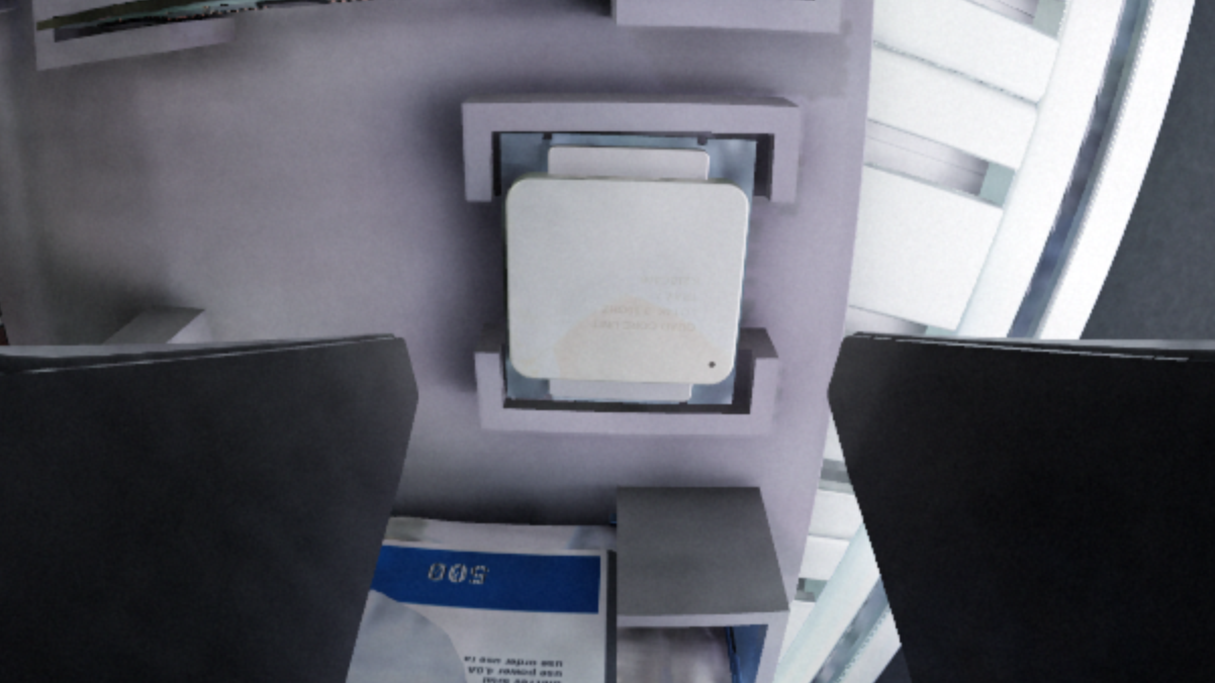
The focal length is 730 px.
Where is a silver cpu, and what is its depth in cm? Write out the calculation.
Pixel: (641, 302)
Opposite edges: (619, 401), (629, 135)
Size in pixels = √((629 − 619)² + (401 − 135)²) = 266 px
True size ≈ 5.1 cm
Distance from the camera = focal length × true size ÷ size in pixels = 730 × 5.1 ÷ 266 = 14.0 cm
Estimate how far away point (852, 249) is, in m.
0.14
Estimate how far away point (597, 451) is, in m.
0.16
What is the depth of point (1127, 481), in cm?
3.6
